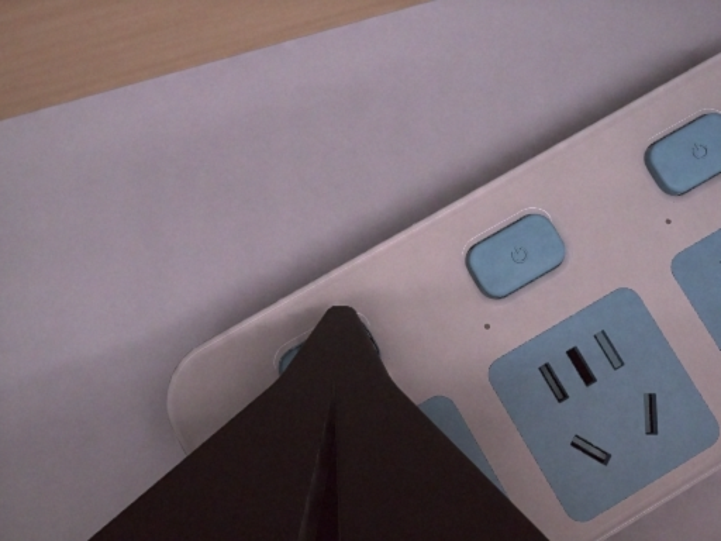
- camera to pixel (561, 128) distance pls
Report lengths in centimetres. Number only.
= 15.9
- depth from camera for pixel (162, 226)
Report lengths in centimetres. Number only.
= 15.5
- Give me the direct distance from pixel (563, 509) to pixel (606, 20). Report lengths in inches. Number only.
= 4.7
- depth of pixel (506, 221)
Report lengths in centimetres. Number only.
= 12.6
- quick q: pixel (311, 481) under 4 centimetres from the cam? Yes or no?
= No.
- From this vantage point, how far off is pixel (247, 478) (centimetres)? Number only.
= 6.1
